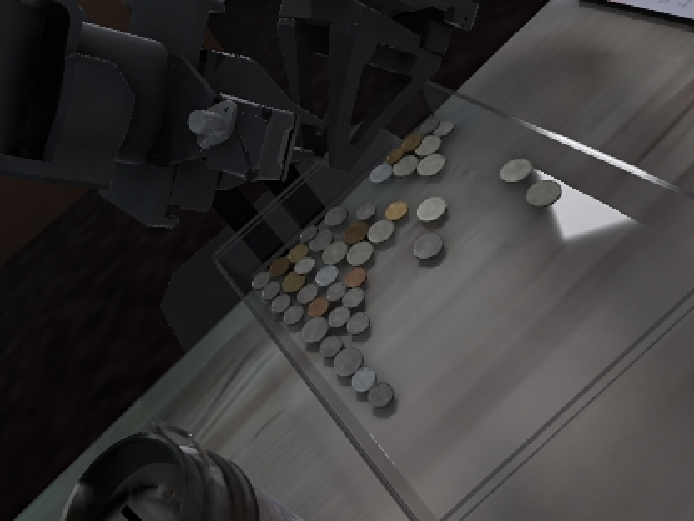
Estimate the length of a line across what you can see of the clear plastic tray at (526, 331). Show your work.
Real size ≈ 25.3 cm
Opposite edges: (322, 403), (603, 153)
Size in the image = √((603 - 322)² + (403 - 153)²) = 376 px
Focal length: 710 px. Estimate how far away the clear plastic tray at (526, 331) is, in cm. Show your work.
Distance = focal length · real size / size in the image = 710 · 25.3 / 376 = 47.8 cm
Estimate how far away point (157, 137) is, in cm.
30.5
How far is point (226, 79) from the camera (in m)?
0.310
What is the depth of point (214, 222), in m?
2.067
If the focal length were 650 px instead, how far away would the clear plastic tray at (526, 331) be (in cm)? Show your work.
Distance = focal length · real size / size in the image = 650 · 25.3 / 376 = 43.7 cm
